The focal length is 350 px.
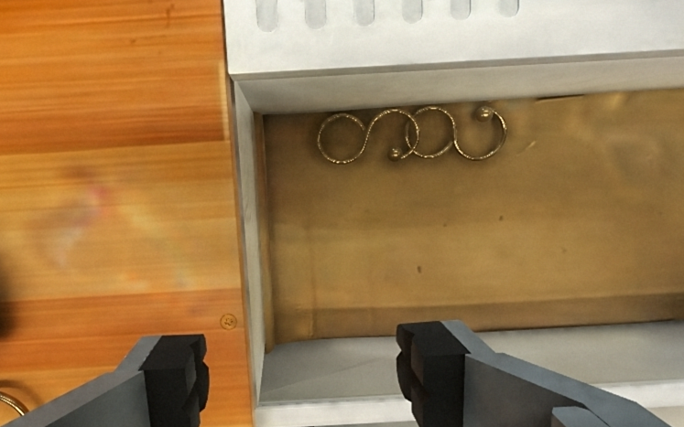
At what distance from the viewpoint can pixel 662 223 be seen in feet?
0.900

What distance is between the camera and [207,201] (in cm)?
13.5

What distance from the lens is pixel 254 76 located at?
0.138 metres

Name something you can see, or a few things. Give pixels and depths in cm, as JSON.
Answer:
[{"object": "curved metal wire", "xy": [483, 117], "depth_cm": 25.6}, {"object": "metal hook", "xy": [17, 404], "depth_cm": 12.4}]

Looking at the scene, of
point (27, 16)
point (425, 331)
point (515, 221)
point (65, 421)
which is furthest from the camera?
point (515, 221)

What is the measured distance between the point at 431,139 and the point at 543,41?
0.382 ft

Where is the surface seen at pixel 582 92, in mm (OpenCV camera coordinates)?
(157, -83, 271)

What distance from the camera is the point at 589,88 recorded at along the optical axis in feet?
0.836

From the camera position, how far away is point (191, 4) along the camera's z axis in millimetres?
126

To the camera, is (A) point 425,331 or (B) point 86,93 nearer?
(A) point 425,331

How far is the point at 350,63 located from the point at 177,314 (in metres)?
0.124

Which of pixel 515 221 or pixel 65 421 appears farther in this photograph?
pixel 515 221

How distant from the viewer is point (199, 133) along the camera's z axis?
0.431ft

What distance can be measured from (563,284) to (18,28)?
12.64 inches

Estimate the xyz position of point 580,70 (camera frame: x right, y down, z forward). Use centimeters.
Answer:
(11.4, -7.2, 20.0)

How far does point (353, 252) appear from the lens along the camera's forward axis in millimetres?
246

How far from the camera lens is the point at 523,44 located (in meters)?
0.151

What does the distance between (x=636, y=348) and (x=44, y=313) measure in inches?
11.99
